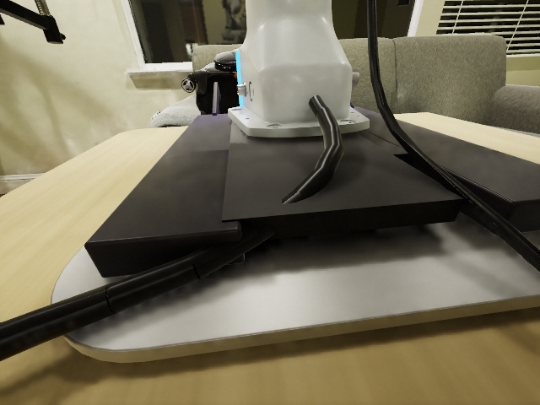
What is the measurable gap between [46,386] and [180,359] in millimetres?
50

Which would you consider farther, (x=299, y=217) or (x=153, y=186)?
(x=153, y=186)

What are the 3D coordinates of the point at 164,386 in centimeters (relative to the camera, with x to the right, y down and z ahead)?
(-4.0, 7.0, 8.7)

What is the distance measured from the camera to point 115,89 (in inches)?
62.87

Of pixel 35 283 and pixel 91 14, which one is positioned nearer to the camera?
pixel 35 283

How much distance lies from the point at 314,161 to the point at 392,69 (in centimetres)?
167.1

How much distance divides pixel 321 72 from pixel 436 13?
219.9cm

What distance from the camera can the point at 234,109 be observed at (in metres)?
0.353

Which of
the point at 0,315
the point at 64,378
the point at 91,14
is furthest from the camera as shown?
the point at 91,14

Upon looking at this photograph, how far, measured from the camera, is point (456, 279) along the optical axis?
0.115 metres

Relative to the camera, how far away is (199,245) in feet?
0.388

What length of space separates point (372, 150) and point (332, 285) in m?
0.141

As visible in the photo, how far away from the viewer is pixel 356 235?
0.147m

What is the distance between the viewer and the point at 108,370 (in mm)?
93

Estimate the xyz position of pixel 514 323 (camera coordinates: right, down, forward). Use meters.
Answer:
(0.110, 0.055, 0.104)

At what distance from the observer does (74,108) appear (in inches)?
63.77

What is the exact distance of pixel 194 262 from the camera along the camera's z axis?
0.362 ft

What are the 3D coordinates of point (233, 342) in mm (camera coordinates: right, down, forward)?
(-15, 58, 95)

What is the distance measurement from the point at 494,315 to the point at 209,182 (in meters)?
0.173

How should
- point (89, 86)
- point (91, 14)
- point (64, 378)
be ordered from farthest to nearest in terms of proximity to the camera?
point (89, 86) > point (91, 14) > point (64, 378)

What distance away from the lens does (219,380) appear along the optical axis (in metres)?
0.089

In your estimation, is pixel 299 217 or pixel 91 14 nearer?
pixel 299 217

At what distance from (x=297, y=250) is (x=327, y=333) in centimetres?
4.8
